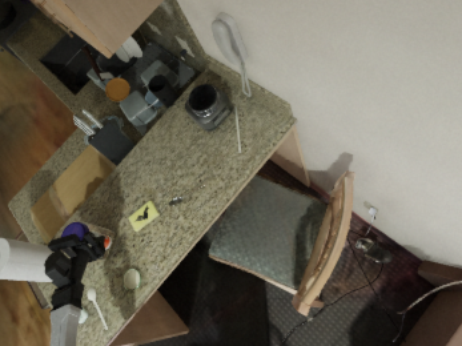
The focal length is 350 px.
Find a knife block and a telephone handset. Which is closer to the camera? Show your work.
Knife block: pixel (120, 147), depth ≈ 157.8 cm
Telephone handset: pixel (220, 32), depth ≈ 102.9 cm
Depths: 102.9 < 157.8
Closer: telephone handset
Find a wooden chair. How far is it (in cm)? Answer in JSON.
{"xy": [278, 228], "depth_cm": 151.1}
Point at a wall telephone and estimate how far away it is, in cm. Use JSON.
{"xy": [238, 49], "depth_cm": 112.2}
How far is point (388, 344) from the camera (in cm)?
173.4
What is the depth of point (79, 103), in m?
1.95
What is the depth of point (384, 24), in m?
0.61
